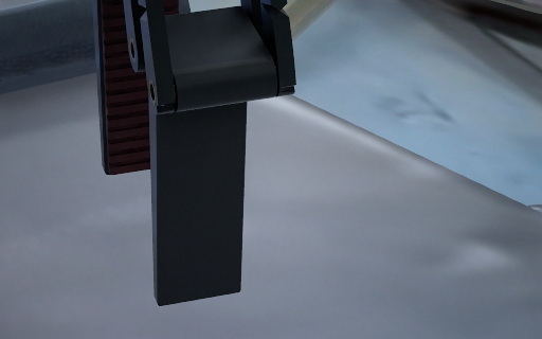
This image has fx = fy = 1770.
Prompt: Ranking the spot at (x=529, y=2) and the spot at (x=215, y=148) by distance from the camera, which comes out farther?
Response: the spot at (x=529, y=2)

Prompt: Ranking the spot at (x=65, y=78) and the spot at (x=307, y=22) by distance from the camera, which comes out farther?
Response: the spot at (x=307, y=22)

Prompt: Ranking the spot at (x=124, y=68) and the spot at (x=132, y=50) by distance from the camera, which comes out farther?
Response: the spot at (x=124, y=68)

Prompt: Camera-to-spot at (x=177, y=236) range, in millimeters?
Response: around 454 millimetres

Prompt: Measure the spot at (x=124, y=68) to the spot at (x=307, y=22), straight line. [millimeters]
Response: around 1579 millimetres

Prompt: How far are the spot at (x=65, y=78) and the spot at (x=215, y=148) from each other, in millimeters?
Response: around 292 millimetres

